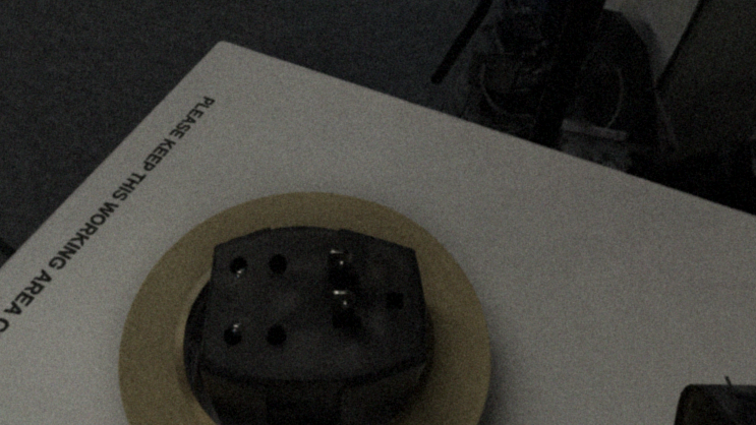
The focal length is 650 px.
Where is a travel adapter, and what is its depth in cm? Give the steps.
Position in the image: (357, 331)
Opposite edges: (203, 336), (426, 336)
Apparent size = 426 - 203 = 223 px
Physical size ~ 6.0 cm
Distance = focal length * physical size / apparent size = 650 * 6.0 / 223 = 17.5 cm
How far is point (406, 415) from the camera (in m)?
0.189
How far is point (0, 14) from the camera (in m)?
1.575
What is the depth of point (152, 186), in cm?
27.7
